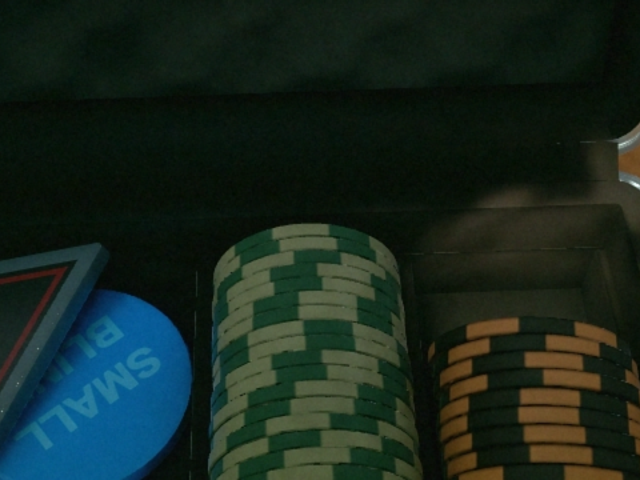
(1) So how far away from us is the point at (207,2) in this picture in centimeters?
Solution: ~21.6 centimeters.
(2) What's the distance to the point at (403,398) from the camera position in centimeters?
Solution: ~18.6 centimeters.
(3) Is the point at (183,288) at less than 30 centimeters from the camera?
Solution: Yes.
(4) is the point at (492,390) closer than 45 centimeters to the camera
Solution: Yes.
